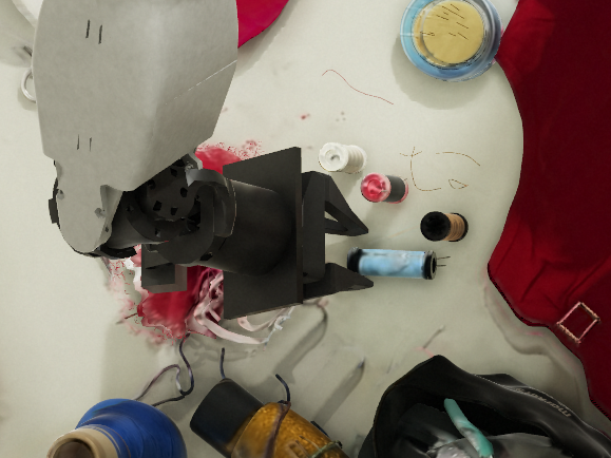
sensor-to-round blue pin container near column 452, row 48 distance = 1.86 metres
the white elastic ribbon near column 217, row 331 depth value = 1.92 metres
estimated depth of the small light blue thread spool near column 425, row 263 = 1.87 metres
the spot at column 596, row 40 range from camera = 1.85 metres
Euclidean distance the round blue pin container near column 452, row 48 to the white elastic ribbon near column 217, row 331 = 0.25 metres
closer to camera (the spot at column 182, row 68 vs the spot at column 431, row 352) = the spot at column 182, row 68
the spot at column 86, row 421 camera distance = 1.84 metres
